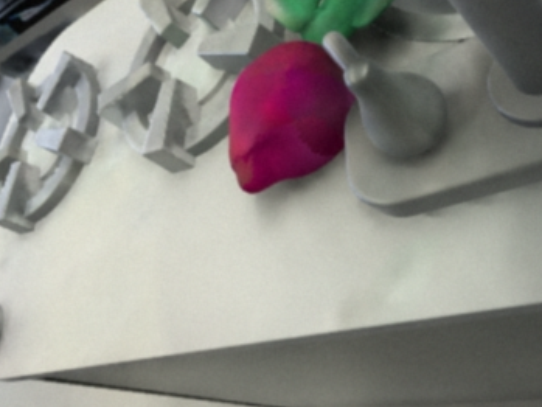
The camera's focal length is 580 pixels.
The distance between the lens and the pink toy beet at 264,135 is 24 centimeters.
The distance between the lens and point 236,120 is 25 centimeters.
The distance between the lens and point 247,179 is 25 centimeters.
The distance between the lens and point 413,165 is 21 centimeters.
